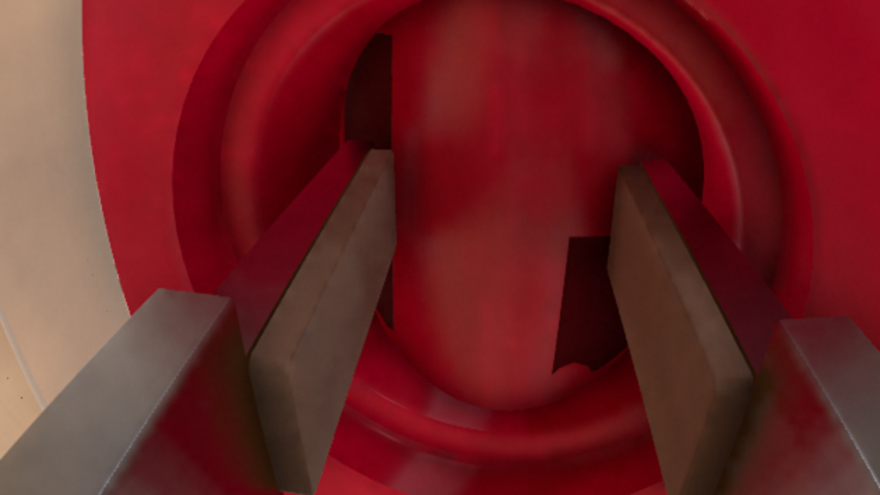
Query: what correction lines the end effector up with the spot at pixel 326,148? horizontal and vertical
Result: left 2.8 centimeters, then up 0.3 centimeters
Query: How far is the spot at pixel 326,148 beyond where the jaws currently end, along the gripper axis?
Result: about 1.3 centimeters
